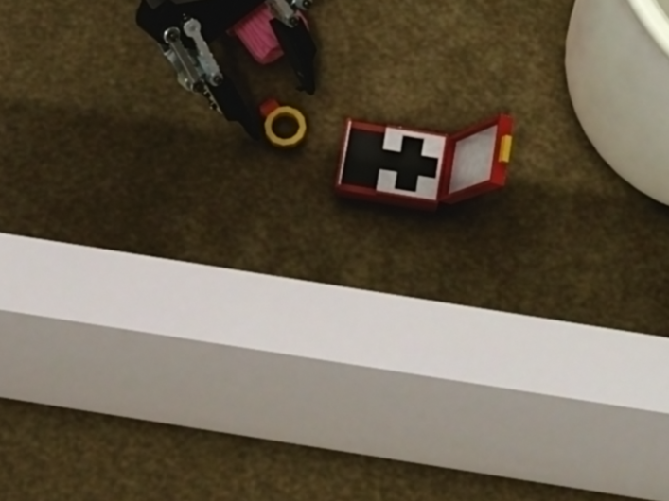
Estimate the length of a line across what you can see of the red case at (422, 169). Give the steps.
Actual size ≈ 5.2 cm
Opposite edges: (422, 130), (424, 210)
Apparent size = sqrt((424 - 422)^2 + (210 - 130)^2) = 80 px
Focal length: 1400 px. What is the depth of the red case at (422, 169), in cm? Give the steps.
Depth = focal length * actual size / apparent size = 1400 * 5.2 / 80 = 91.0 cm
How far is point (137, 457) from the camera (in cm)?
84.9
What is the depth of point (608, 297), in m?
0.897
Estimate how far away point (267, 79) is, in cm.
91.7
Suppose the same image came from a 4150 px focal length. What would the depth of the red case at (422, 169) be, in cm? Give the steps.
Depth = focal length * actual size / apparent size = 4150 * 5.2 / 80 = 269.8 cm
